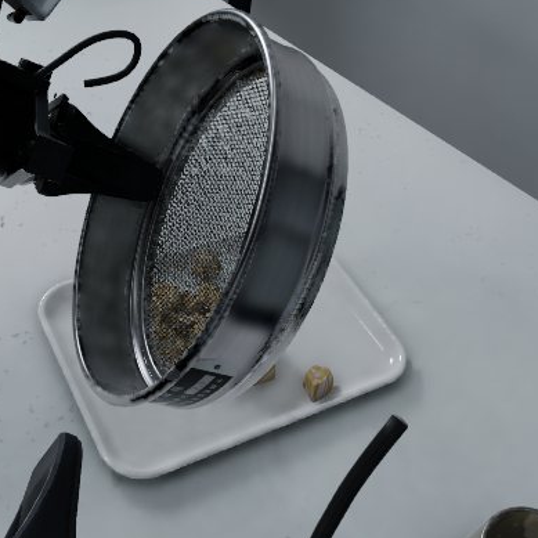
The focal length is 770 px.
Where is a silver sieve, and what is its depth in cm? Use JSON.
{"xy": [195, 57], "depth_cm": 43.8}
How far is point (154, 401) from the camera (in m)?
0.379
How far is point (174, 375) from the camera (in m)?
0.336
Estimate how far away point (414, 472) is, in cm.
57.3
